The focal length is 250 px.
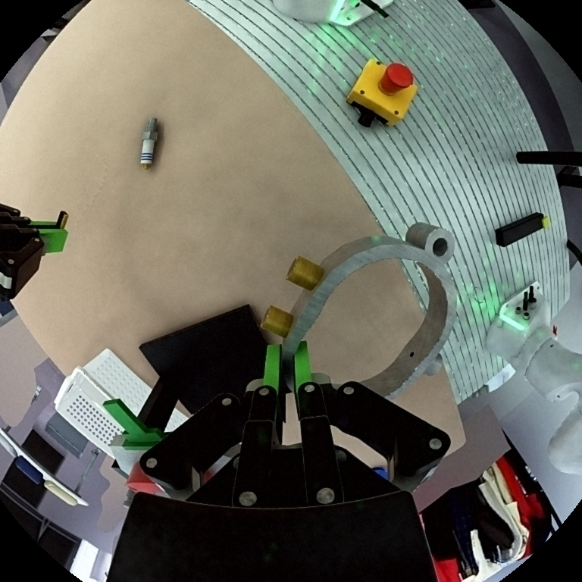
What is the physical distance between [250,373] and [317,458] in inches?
9.64

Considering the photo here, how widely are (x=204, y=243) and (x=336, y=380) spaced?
24.6 cm

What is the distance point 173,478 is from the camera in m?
0.068

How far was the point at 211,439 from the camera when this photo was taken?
106 millimetres

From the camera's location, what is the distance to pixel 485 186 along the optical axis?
33.5cm

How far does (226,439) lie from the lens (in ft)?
0.361

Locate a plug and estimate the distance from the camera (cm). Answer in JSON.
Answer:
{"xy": [146, 159], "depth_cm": 20.1}

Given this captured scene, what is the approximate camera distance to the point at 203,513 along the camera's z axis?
0.094 feet

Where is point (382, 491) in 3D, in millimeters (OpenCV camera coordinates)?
(31, 68, 60)

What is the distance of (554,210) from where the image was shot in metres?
0.334

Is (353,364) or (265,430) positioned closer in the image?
(265,430)

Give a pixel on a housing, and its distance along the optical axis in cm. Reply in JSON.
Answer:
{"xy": [350, 258], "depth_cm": 12.0}

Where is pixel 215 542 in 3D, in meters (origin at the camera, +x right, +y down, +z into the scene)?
(-0.012, 0.041, 0.024)

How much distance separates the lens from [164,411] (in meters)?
0.262

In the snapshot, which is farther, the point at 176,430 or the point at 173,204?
the point at 173,204

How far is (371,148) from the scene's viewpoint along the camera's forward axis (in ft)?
1.052

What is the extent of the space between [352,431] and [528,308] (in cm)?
58.7

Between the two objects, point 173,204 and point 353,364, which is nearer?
point 173,204

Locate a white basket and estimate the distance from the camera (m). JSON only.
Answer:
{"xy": [94, 383], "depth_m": 0.236}

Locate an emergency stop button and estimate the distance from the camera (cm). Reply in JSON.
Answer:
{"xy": [395, 79], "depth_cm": 19.8}

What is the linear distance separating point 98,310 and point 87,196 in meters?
0.160
